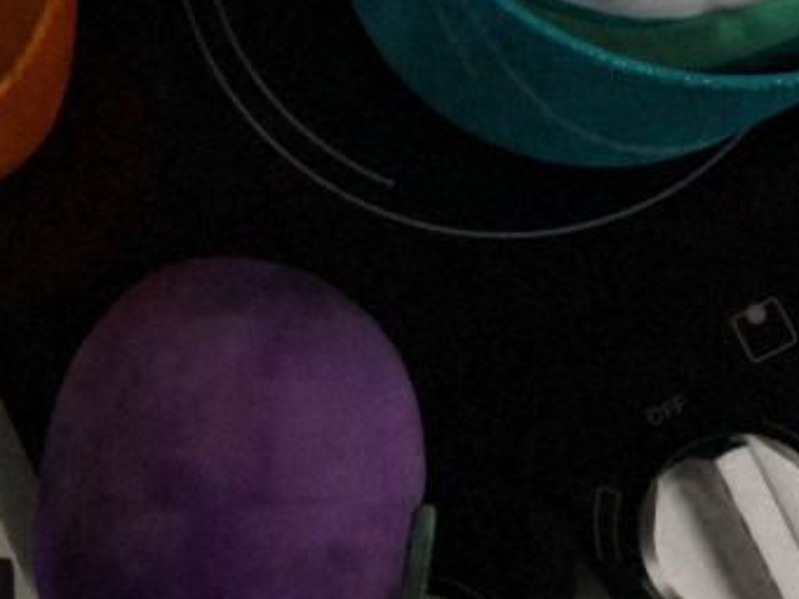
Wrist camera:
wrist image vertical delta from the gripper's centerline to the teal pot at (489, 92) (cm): 8.1 up
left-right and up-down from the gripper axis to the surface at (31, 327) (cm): 5.4 left, then 3.3 up
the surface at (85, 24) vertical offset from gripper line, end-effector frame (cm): 9.7 up
